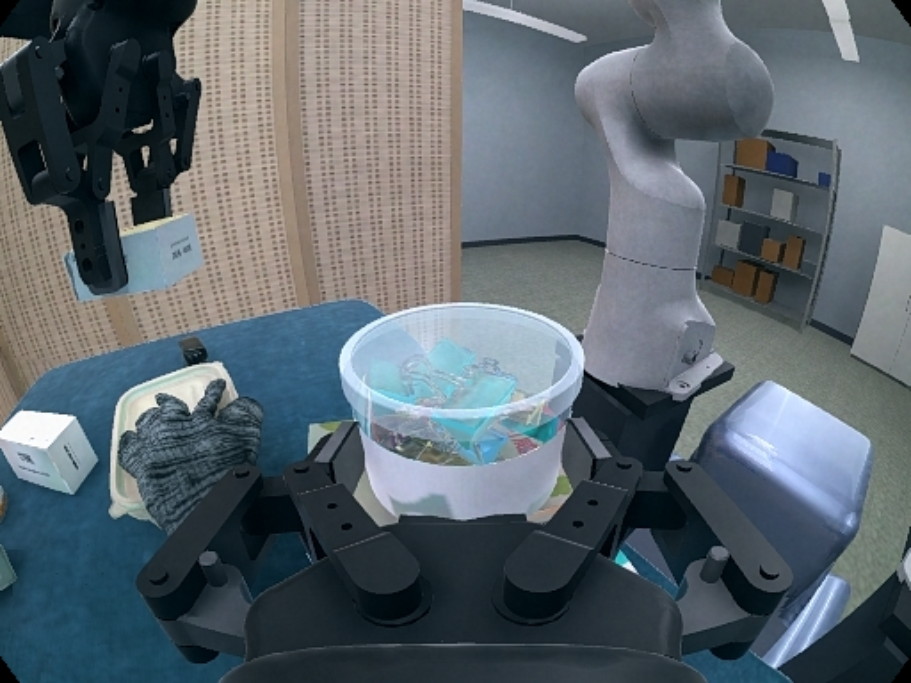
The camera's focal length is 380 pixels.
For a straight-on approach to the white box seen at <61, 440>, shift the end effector 14.9 in left and 2.5 in down.
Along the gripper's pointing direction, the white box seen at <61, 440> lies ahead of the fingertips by 1.7 in.
